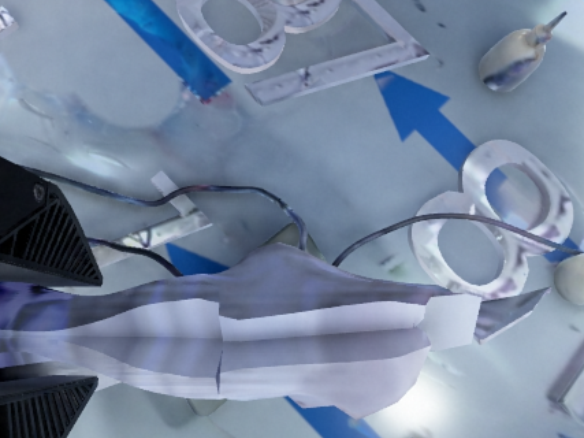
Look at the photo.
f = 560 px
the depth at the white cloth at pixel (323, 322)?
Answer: Roughly 15.5cm from the viewpoint.
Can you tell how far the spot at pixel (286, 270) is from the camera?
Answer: Depth: 16.9cm.
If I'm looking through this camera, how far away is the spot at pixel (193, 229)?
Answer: I'd estimate 42.8cm.
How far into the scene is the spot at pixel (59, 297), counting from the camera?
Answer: It's about 16.6cm away.
